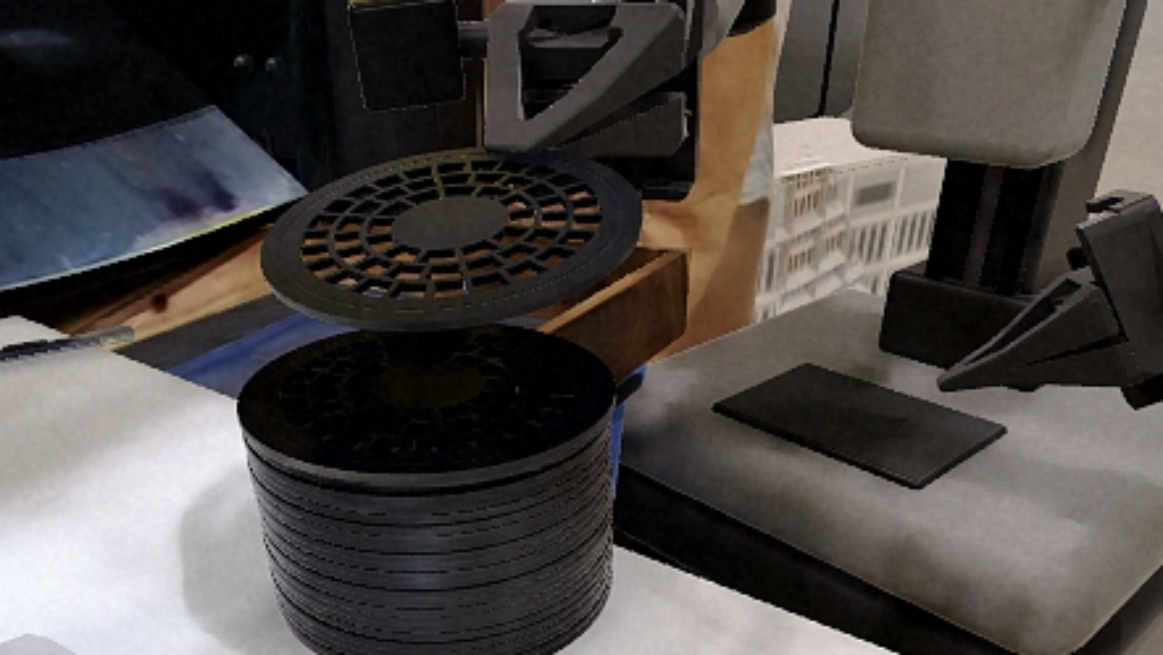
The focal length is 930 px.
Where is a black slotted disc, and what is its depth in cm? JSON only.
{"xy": [282, 253], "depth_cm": 23.9}
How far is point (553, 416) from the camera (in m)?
0.229
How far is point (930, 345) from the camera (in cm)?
92.0
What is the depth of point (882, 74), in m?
0.758
